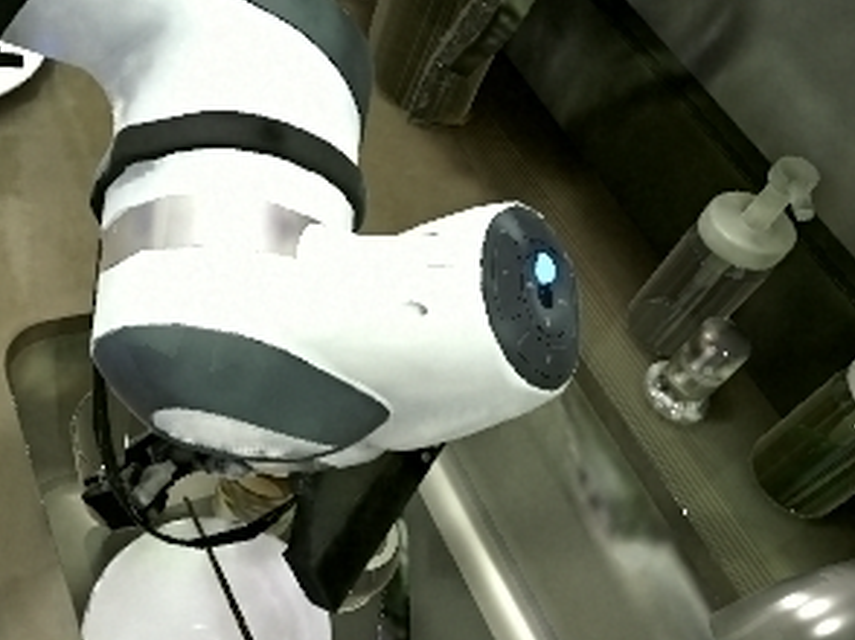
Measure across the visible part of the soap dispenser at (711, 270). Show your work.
Physical size ≈ 16.2 cm
Opposite edges: (647, 348), (804, 160)
Size in the image = √((804 - 647)² + (348 - 160)²) = 245 px
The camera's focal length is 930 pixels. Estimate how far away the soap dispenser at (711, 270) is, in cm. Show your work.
Distance = focal length · physical size / size in the image = 930 · 16.2 / 245 = 61.5 cm
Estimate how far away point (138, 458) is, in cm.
53.6
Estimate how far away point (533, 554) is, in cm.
77.8
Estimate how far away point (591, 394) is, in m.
0.670
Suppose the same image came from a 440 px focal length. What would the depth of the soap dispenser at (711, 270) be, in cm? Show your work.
Distance = focal length · physical size / size in the image = 440 · 16.2 / 245 = 29.1 cm
